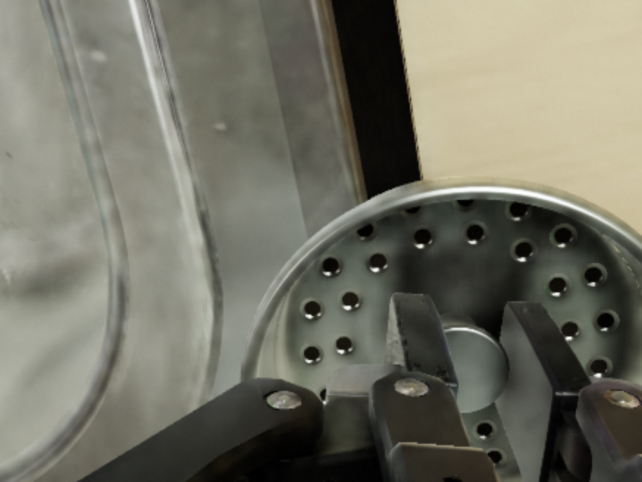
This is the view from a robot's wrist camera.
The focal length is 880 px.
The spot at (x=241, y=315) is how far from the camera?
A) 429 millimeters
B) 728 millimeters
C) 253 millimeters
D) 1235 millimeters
C)
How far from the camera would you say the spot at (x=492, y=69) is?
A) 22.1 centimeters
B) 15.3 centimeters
A)
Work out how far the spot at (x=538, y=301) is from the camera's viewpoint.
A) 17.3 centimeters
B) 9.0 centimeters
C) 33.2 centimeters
A)
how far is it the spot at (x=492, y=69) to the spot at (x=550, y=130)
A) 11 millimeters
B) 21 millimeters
B)
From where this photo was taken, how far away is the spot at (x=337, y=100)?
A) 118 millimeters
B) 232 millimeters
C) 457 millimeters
B)
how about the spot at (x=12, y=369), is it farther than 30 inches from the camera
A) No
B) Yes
A)
